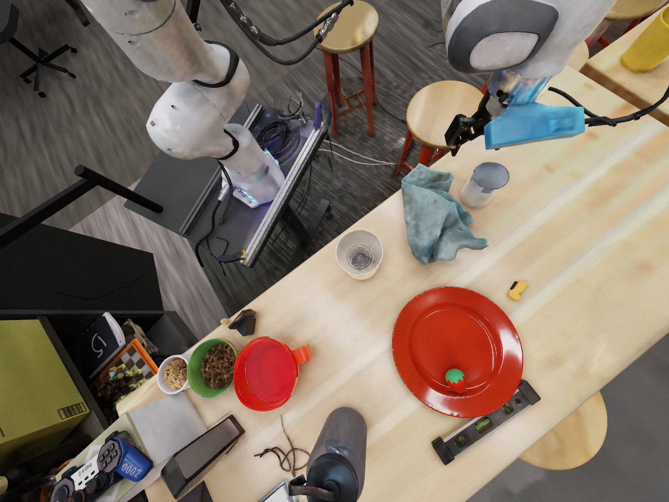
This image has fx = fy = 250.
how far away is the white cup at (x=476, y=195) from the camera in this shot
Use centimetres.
56.9 centimetres.
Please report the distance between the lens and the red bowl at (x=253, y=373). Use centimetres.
55.5 centimetres.
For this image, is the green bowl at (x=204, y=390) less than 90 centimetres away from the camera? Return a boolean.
True
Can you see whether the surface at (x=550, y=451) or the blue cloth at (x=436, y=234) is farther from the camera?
The surface at (x=550, y=451).
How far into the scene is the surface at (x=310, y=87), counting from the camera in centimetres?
204.3 centimetres.
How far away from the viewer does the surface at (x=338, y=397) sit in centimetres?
55.5 centimetres.
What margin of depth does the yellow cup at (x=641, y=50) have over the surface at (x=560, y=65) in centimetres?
28.3 centimetres.
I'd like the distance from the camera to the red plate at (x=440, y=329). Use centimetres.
55.5 centimetres.
